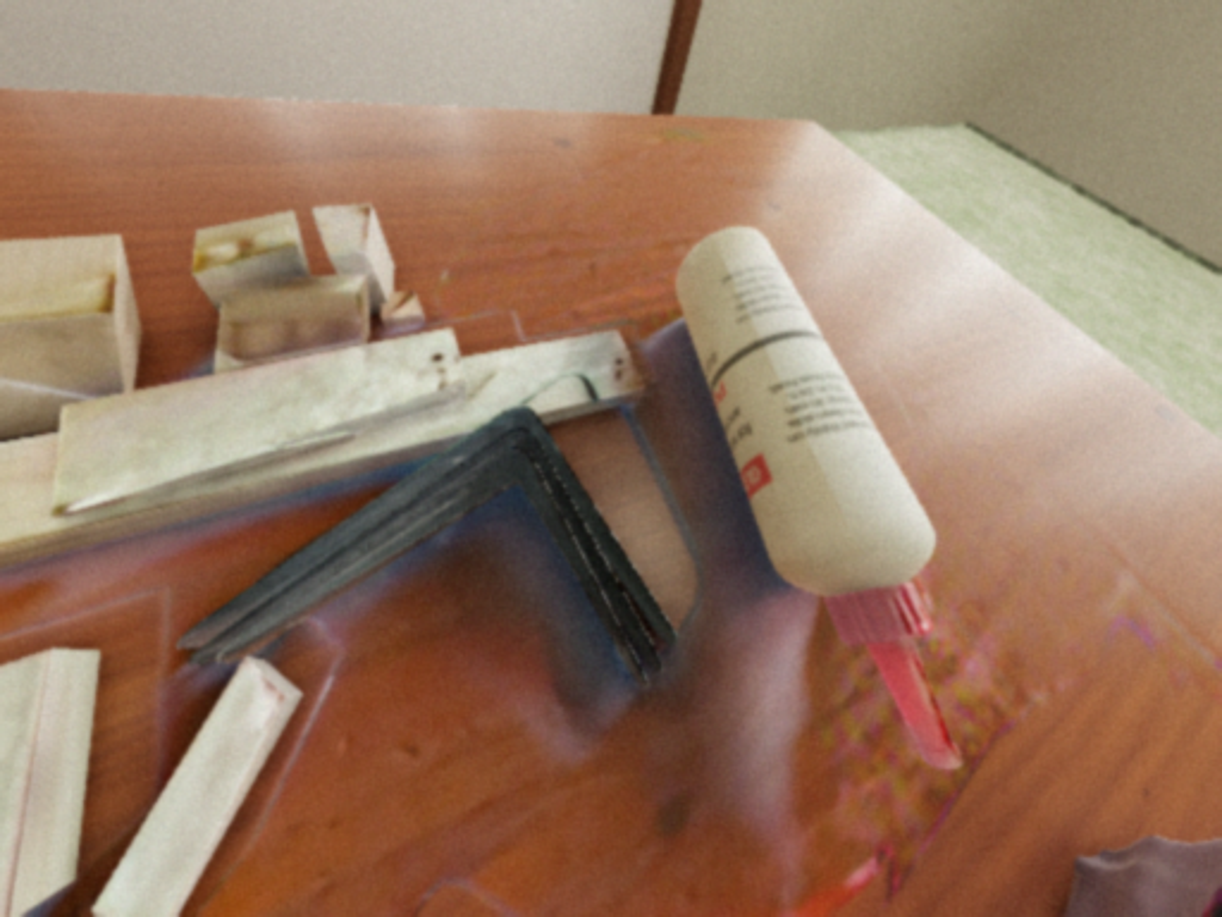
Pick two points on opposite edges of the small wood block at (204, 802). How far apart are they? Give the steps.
True size ~ 1.9 cm
Edge pixels: (169, 781), (231, 818)
Size in the image = sqrt((231 - 169)**2 + (818 - 781)**2) = 72 px
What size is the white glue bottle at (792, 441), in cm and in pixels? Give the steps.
True size ~ 18.1 cm
Edge pixels: (686, 258), (876, 586)
Size in the image = sqrt((876 - 686)**2 + (586 - 258)**2) = 379 px
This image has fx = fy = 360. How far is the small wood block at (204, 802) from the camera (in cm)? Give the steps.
Depth = focal length * true size / size in the image = 360 * 1.9 / 72 = 9.5 cm
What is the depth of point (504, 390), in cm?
17.4
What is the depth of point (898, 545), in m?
0.120
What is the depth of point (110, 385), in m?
0.139
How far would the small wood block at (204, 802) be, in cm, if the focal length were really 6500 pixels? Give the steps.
Depth = focal length * true size / size in the image = 6500 * 1.9 / 72 = 171.5 cm
